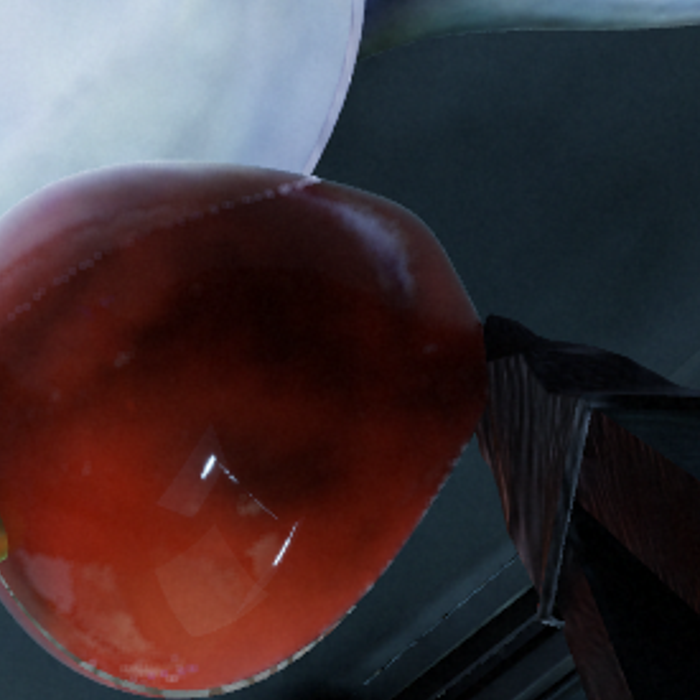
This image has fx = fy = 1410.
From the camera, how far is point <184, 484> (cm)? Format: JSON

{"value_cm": 11.7}

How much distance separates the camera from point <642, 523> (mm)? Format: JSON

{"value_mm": 116}

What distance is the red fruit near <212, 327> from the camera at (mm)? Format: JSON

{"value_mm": 119}

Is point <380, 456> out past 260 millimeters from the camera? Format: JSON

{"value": false}

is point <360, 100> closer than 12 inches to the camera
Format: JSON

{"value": true}

